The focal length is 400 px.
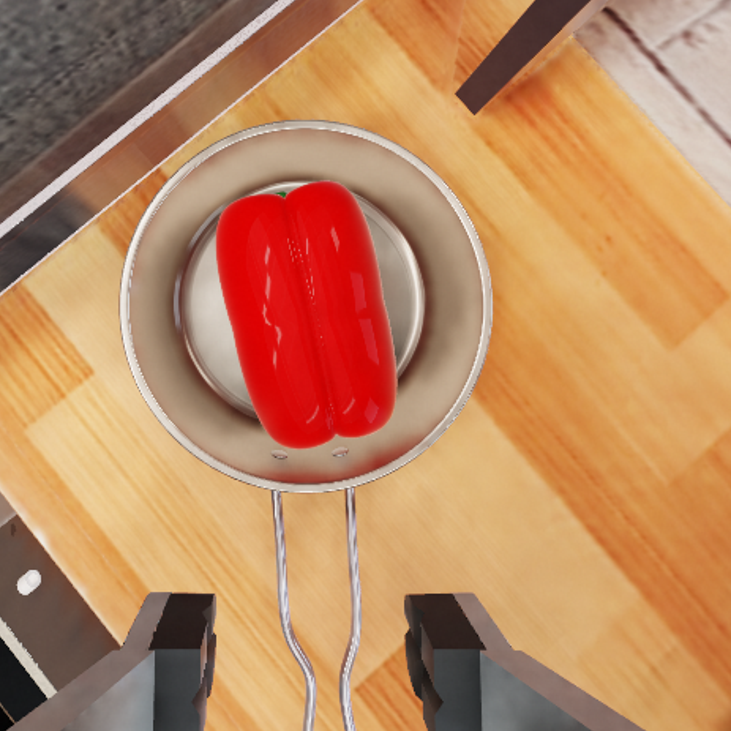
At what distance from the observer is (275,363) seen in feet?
0.31

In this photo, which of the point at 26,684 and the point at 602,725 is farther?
the point at 26,684

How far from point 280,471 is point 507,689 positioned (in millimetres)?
60

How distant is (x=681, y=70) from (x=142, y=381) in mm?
190

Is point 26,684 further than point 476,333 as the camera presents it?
Yes

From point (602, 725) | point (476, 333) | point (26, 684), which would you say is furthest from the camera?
point (26, 684)

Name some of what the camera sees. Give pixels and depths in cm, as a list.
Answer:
- red bell pepper [322,392]: 9.9 cm

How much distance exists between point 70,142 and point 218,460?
0.390ft

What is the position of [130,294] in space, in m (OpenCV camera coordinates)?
(-0.065, -0.021, 0.094)

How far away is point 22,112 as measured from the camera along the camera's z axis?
8.3 centimetres

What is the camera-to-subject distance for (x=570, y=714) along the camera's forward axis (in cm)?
7.9

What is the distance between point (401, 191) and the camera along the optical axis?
0.12 m

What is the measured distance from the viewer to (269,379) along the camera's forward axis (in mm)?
97

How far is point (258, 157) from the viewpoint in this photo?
0.10 m

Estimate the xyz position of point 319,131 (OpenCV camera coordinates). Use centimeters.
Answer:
(-1.4, -6.7, 9.9)

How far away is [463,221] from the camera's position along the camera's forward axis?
111 mm

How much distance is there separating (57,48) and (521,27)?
12.6 centimetres

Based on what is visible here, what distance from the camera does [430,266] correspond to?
13.6cm
